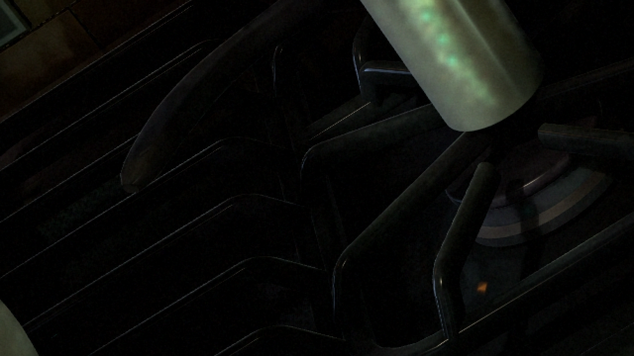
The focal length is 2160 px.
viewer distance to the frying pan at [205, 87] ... 41.6 in
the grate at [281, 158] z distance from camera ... 44.3 in
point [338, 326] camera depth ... 38.8 in
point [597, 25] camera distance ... 45.0 in
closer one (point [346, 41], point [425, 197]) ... Point [425, 197]
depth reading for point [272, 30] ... 43.1 in
